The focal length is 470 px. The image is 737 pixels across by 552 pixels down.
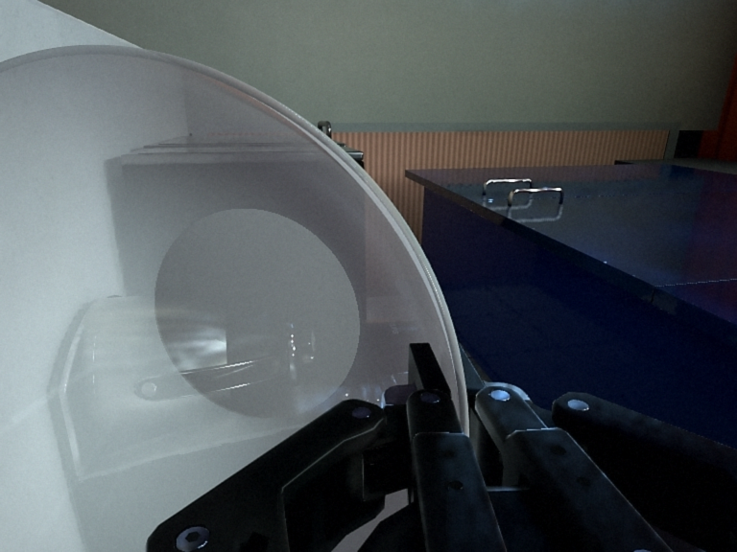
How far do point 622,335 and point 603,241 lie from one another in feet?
0.41

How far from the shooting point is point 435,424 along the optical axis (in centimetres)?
10.9

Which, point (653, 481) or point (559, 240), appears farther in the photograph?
point (559, 240)

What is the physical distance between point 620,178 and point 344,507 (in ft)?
4.08

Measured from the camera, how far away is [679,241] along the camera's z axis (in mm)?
635

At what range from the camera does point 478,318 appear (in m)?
1.02

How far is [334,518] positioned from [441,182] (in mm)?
1018

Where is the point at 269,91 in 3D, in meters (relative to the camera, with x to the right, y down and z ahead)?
(-0.280, -0.520, 1.330)

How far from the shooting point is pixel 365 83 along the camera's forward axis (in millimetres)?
1379

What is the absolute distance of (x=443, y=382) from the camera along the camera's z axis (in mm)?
134

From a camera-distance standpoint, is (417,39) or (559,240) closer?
(559,240)

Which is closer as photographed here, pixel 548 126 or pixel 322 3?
pixel 322 3

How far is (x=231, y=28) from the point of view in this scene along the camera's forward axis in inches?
49.50

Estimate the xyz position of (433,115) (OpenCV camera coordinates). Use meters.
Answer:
(0.199, -0.495, 1.454)

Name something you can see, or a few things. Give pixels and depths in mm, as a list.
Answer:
- cupboard door (618, 254): 577 mm

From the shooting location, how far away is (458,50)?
55.31 inches

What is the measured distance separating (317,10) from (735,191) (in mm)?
1105

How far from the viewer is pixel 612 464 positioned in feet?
0.38
